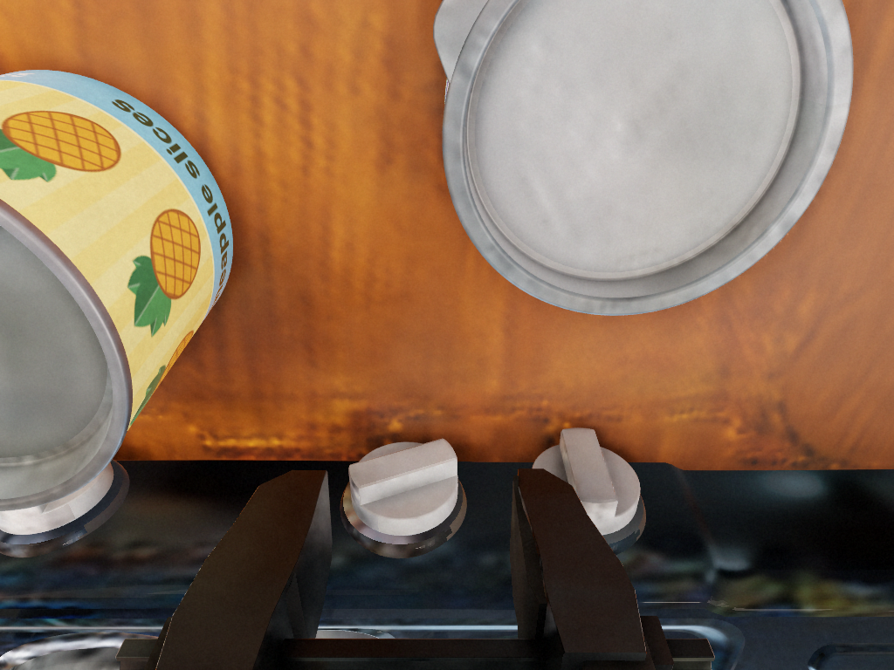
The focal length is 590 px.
**Question:** How wide does the stove knob near (409, 481) measure? In centimetres, please. Don't use digits.
**Answer:** Three centimetres

**Question:** What distance separates the stove knob near (409, 481) from the camera? In centimetres, please. Don't use digits.
**Answer:** Fifteen centimetres

